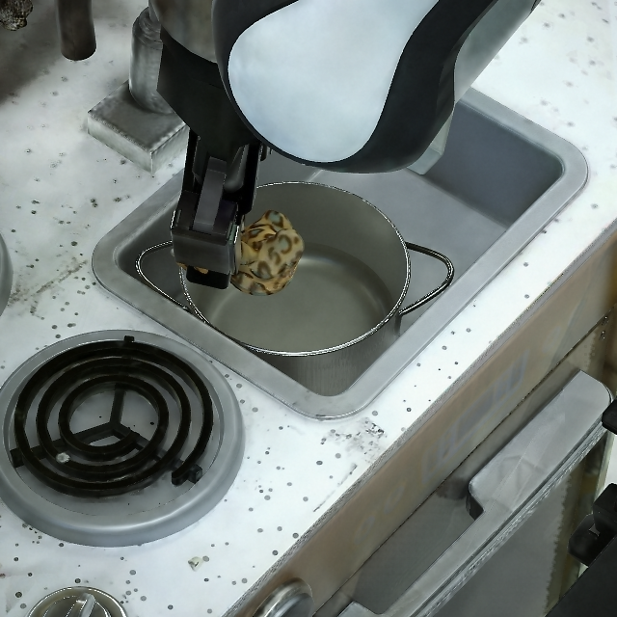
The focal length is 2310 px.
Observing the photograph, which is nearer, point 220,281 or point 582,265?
point 220,281

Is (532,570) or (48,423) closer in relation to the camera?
(48,423)

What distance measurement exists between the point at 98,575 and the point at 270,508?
95mm

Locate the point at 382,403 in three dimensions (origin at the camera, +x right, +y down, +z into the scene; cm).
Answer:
(3.9, 5.0, 122.5)

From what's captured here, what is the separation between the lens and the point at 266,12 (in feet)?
2.76

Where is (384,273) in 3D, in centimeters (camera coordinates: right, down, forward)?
(4.4, -2.0, 134.1)

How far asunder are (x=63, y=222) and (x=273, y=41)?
478 millimetres

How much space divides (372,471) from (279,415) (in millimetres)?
59

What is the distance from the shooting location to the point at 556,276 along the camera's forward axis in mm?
1285

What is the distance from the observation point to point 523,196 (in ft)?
4.51

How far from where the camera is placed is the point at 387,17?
0.82 metres

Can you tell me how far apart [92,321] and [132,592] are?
17.6 cm

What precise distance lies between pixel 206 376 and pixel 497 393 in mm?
186

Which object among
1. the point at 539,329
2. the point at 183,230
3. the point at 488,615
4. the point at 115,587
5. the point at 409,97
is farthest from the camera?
the point at 488,615

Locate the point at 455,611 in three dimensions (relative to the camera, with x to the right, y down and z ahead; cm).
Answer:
(9.4, 19.3, 147.2)

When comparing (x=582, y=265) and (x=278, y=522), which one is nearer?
(x=278, y=522)

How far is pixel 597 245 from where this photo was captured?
4.293ft

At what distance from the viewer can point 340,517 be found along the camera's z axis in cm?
121.1

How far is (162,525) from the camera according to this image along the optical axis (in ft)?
3.81

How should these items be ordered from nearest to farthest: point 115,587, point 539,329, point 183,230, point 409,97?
point 409,97, point 183,230, point 115,587, point 539,329

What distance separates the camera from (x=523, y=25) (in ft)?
4.64

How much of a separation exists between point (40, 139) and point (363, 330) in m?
0.22

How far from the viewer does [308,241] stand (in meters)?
1.36
